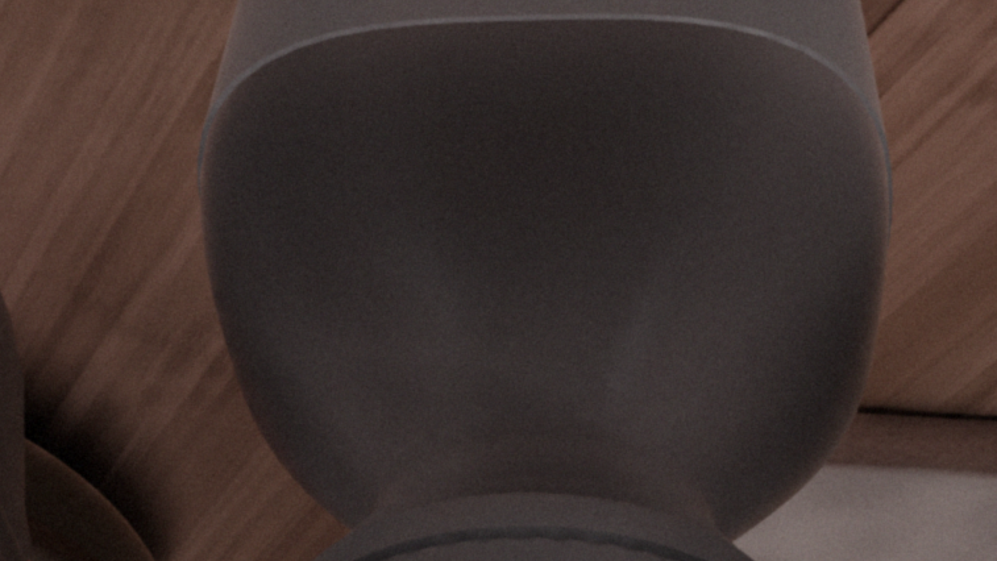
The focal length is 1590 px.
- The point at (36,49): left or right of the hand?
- Left.
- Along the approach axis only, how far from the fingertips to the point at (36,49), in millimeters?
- 155 mm.
